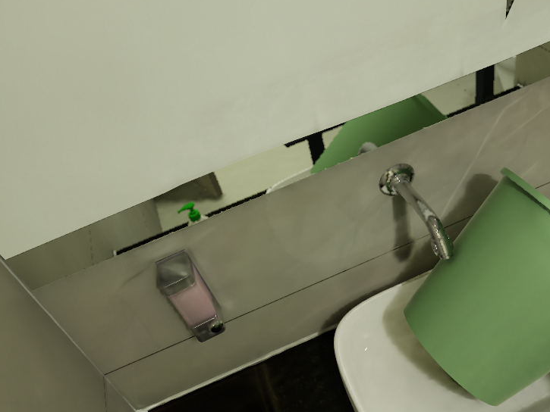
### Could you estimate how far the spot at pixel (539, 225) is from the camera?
0.769 m

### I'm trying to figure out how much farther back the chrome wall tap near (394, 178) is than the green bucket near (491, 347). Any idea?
0.144 m

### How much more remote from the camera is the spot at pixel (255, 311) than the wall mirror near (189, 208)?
0.212 m

